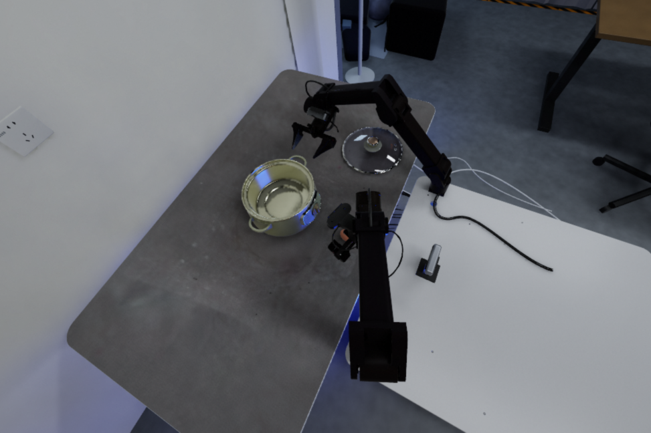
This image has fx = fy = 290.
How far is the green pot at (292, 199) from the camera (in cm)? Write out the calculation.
True size ≈ 27.0 cm
Opposite edges: (270, 161), (291, 235)
Size in pixels = sqrt((291 - 270)^2 + (235 - 161)^2) = 77 px
Distance from the camera = focal length * true size / size in pixels = 290 * 27.0 / 77 = 101.7 cm
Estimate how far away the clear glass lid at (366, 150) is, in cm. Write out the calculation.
True size ≈ 23.9 cm
Opposite edges: (342, 150), (403, 150)
Size in pixels = 403 - 342 = 61 px
Distance from the camera = focal length * true size / size in pixels = 290 * 23.9 / 61 = 113.6 cm
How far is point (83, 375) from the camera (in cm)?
103.6
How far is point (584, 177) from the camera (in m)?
1.86
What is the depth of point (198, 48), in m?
1.01
